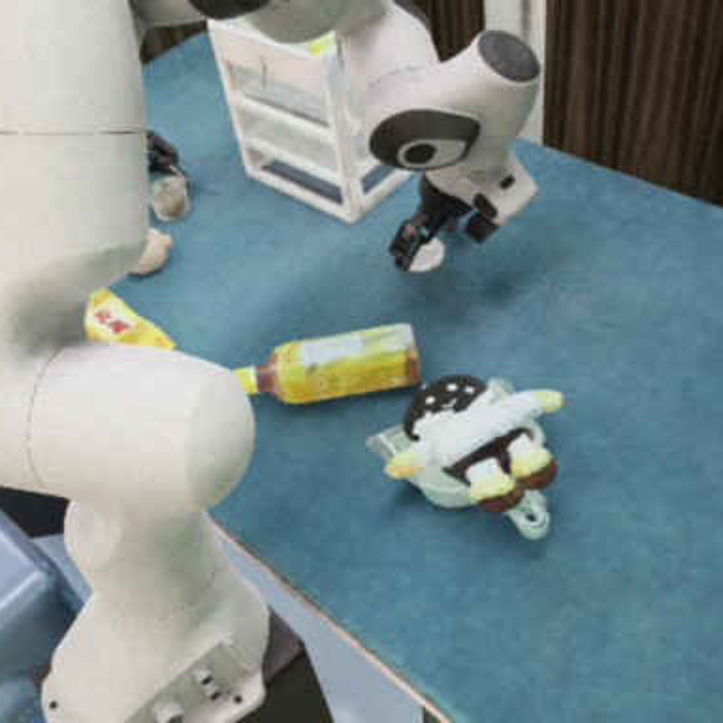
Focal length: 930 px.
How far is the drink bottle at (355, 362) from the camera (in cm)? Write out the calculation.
True size ≈ 18.4 cm
Edges: (256, 379), (417, 352)
Size in pixels = √((417 − 256)² + (379 − 352)²) = 163 px
Distance from the camera = focal length × true size ÷ size in pixels = 930 × 18.4 ÷ 163 = 105.0 cm
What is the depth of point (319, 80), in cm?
113.8
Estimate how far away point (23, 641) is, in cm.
95.0
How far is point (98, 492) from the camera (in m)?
0.602
